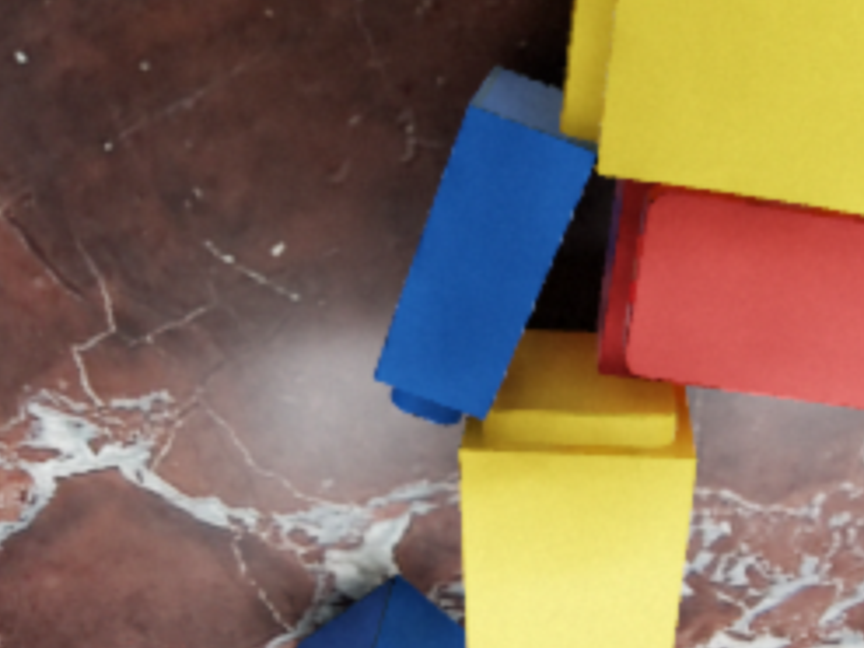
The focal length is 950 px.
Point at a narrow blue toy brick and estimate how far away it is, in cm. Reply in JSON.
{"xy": [526, 204], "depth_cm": 10.8}
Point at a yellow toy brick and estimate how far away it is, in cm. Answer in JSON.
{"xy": [841, 89], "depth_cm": 9.6}
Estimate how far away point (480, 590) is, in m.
0.138
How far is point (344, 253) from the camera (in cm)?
14.6
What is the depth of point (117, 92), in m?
0.135
